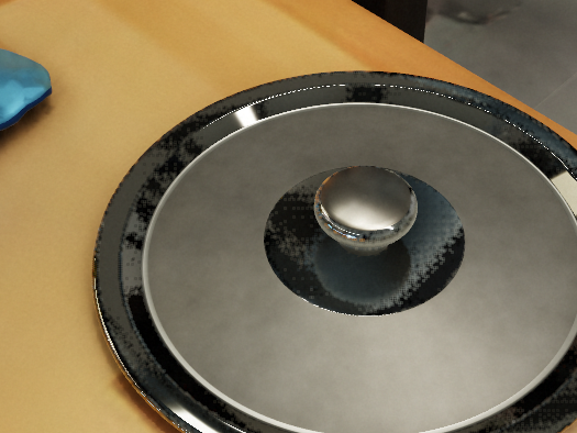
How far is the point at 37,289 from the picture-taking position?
0.546 ft

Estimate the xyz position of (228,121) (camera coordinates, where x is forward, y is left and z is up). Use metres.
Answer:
(0.192, 0.013, 0.020)

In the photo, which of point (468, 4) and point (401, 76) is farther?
point (468, 4)

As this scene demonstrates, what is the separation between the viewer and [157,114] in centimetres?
19.9

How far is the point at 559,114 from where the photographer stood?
1.06 m

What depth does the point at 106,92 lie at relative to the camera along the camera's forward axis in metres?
0.20

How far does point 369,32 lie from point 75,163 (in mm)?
76

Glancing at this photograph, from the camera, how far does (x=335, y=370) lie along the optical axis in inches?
5.89

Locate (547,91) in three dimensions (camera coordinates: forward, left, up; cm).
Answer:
(109.4, -30.9, 14.9)

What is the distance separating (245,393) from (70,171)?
0.07 metres

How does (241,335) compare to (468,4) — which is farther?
(468,4)

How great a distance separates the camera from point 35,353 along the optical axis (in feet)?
0.52

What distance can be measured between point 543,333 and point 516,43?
1.06 meters

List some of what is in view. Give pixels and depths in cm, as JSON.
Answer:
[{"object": "pot lid", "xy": [425, 263], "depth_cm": 16.3}]

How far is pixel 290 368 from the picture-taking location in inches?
5.92

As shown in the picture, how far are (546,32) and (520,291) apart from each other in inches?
42.67

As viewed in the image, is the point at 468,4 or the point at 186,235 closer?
the point at 186,235

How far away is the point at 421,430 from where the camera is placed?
143 millimetres
